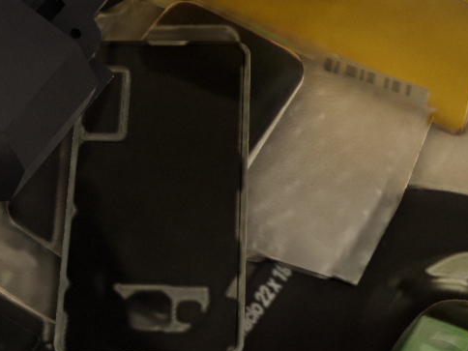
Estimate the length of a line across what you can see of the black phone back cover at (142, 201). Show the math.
Physical size: about 6.8 cm
Opposite edges: (66, 200), (247, 204)
Size in the image = sqrt((247 - 66)^2 + (204 - 200)^2) = 181 px
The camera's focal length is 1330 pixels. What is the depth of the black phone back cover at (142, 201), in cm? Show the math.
Distance = focal length * physical size / size in the image = 1330 * 6.8 / 181 = 50.0 cm
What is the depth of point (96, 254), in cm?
48.7
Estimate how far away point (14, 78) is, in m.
0.33
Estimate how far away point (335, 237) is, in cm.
51.6
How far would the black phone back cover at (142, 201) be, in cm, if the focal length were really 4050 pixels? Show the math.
Distance = focal length * physical size / size in the image = 4050 * 6.8 / 181 = 152.2 cm
